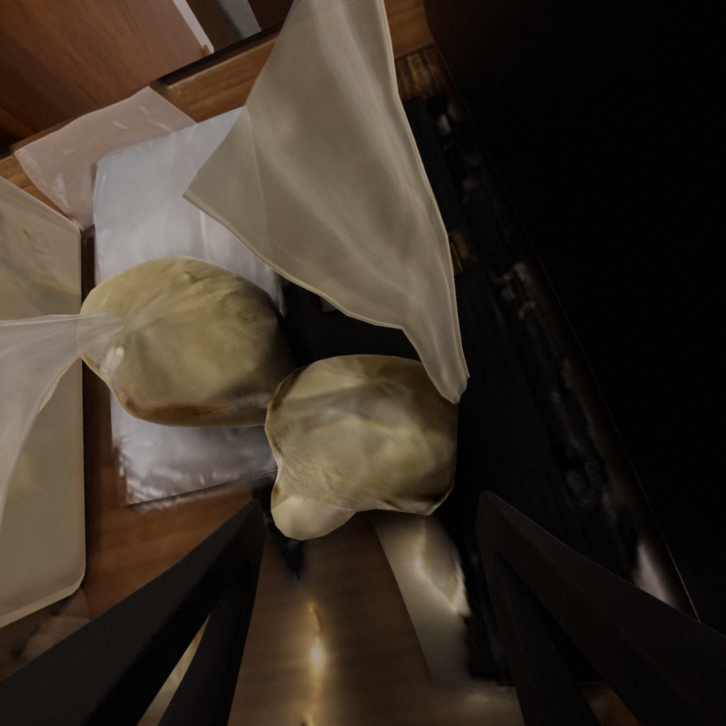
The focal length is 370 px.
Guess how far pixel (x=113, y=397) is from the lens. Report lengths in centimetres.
I'd say 18.3 cm.
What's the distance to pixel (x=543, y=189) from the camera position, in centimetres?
The depth is 12.1 cm.
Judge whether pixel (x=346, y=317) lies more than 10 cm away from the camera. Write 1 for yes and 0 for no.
1
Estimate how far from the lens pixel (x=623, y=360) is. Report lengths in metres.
Roughly 0.107 m.
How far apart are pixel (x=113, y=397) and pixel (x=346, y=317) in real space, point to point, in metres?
~0.122 m
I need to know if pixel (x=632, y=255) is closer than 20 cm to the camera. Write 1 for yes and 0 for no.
1
